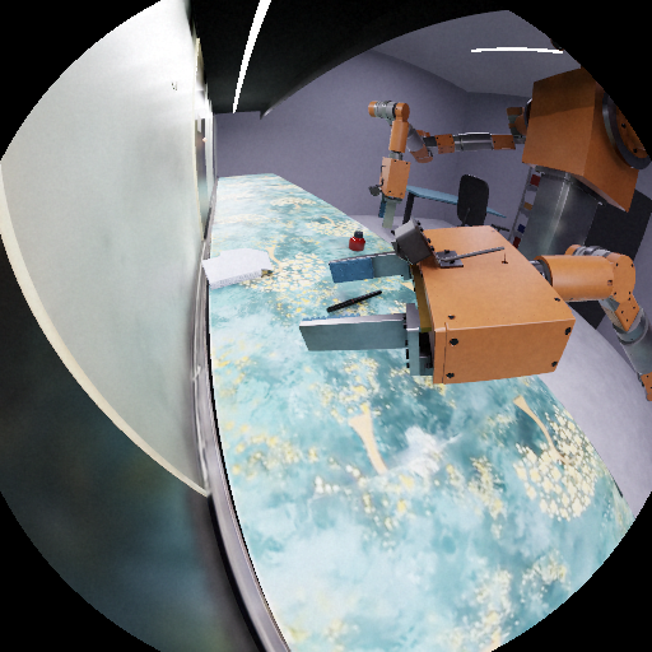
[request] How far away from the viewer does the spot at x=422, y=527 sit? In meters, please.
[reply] It's 0.188 m away.
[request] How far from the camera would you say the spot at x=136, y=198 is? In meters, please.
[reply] Approximately 0.167 m.
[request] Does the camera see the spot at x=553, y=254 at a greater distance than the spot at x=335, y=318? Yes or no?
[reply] yes
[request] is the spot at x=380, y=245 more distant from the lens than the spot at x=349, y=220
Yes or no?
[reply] no
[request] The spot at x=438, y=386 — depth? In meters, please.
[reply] That's 0.336 m.
